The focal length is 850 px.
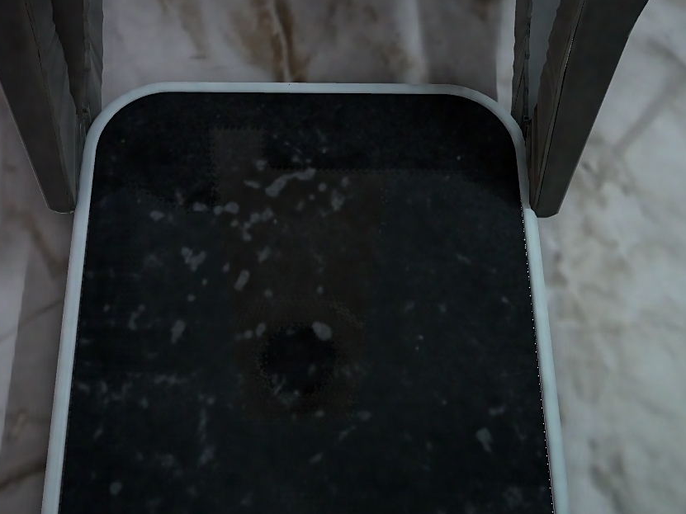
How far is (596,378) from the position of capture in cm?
14.7

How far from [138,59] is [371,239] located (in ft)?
0.213

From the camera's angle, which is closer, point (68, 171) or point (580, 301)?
point (68, 171)

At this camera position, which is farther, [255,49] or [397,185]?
[255,49]

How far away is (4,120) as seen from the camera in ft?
0.524

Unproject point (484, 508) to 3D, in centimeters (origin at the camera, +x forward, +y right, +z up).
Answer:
(12.0, 2.0, -3.6)

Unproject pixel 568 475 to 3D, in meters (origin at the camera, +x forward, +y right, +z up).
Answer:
(0.141, 0.037, -0.036)

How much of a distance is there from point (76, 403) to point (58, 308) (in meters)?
0.030

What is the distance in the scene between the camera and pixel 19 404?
0.142 metres

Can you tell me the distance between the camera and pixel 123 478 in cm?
11.9

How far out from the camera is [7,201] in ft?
0.506

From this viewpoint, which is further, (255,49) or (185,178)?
(255,49)

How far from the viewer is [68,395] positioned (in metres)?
0.123

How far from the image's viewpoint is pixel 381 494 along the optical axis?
0.395ft

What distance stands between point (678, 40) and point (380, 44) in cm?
5.9

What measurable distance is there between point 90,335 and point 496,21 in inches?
3.96

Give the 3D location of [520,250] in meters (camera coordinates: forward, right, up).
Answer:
(0.135, 0.028, 0.001)

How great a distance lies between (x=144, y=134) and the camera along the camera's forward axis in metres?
0.139

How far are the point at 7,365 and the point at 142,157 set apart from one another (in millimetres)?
44

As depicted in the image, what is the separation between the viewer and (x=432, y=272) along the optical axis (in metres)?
0.133

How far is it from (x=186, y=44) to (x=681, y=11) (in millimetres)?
99
